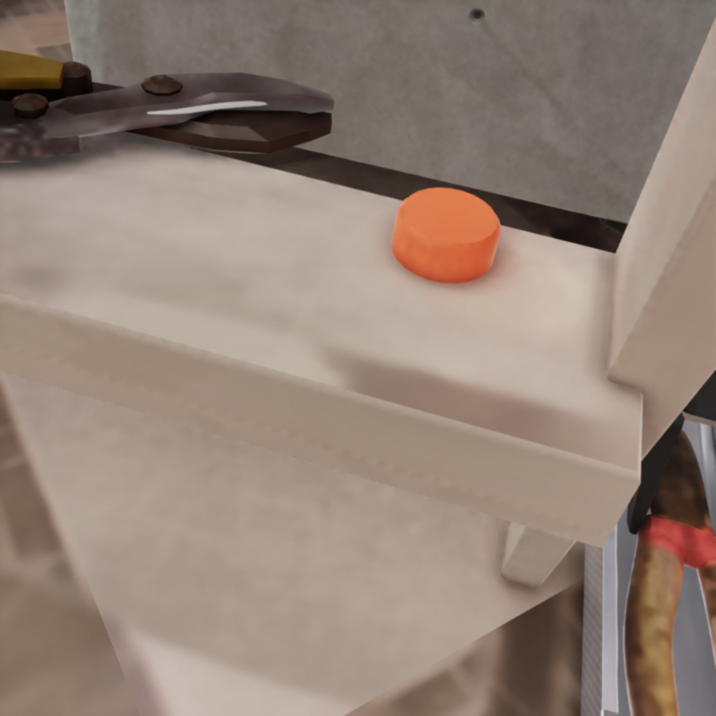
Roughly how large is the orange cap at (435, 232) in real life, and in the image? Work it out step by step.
True size ≈ 2.8 cm
Opposite edges: (394, 224), (497, 246)
Apparent size = √((497 − 394)² + (246 − 224)²) = 105 px
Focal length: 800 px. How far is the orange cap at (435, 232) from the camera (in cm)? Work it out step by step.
Depth = focal length × true size ÷ apparent size = 800 × 2.8 ÷ 105 = 21.3 cm
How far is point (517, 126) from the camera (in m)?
0.506
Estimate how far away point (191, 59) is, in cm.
53.2
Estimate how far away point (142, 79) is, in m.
0.552
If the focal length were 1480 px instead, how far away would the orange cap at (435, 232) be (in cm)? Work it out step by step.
Depth = focal length × true size ÷ apparent size = 1480 × 2.8 ÷ 105 = 39.5 cm
